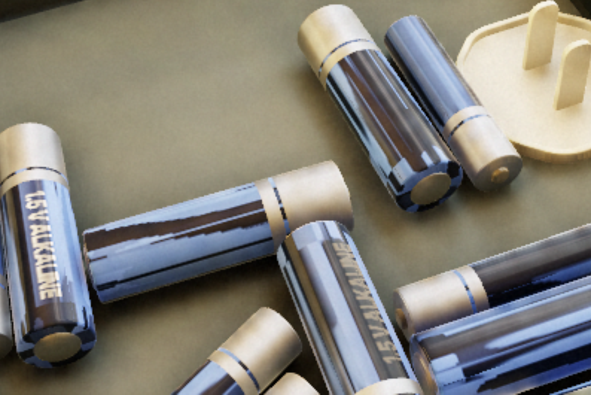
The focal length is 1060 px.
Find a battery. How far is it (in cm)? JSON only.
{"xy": [331, 312], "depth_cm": 17.8}
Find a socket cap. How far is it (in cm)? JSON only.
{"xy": [573, 99], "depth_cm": 21.7}
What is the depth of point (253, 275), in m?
0.201
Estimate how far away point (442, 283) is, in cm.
18.3
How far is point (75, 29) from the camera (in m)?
0.255
